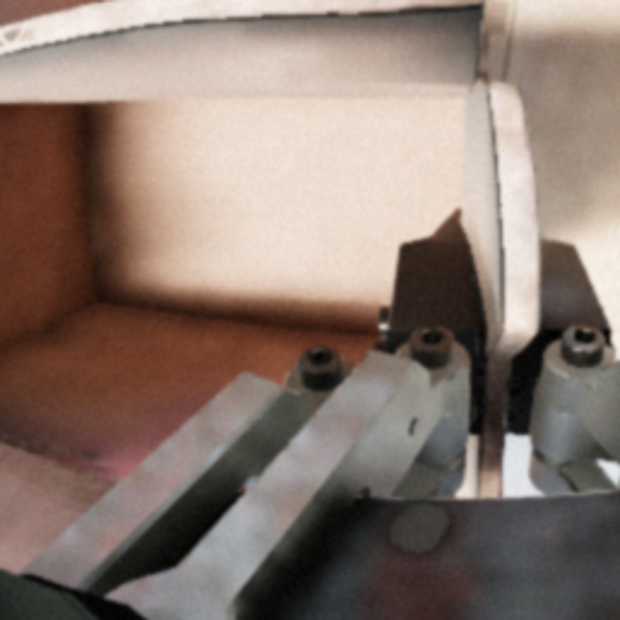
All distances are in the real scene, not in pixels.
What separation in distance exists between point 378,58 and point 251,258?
7.71 inches

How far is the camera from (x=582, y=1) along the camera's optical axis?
28.6cm

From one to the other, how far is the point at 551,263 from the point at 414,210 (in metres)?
0.16

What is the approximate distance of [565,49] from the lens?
303 mm

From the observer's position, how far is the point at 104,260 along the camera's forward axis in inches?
11.91

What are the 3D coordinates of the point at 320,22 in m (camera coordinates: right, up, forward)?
(0.000, 0.032, 0.059)

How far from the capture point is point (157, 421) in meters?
0.20

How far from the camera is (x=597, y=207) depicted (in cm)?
34.1

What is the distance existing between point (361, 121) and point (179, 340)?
0.427ft

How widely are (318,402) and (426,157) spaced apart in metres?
0.19

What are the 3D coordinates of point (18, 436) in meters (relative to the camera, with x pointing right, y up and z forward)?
(-0.103, -0.047, 0.181)

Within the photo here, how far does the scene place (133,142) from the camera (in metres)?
0.27

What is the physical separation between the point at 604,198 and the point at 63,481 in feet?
1.14

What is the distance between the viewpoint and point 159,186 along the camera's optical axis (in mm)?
276

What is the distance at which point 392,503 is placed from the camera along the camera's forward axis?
4.9 centimetres

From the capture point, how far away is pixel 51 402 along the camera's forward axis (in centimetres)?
20.5

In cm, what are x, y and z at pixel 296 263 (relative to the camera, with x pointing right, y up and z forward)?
(-0.6, 2.2, 26.5)

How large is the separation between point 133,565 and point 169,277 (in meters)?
0.26
